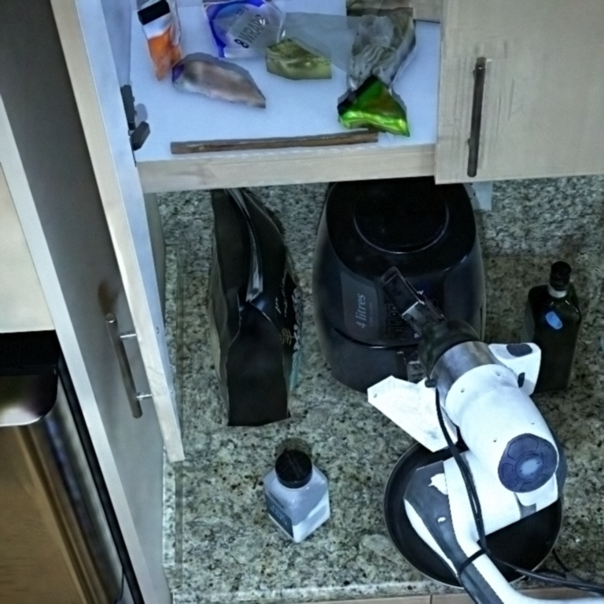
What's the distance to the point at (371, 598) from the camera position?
The camera is 7.7 feet from the point at (371, 598).
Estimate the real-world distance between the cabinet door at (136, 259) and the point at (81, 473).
roughly 1.2 feet
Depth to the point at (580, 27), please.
5.9 feet or so.
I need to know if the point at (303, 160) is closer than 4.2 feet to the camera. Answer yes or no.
No.
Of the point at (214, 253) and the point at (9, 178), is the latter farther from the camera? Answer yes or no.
No.
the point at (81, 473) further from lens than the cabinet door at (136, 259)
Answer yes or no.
Yes.
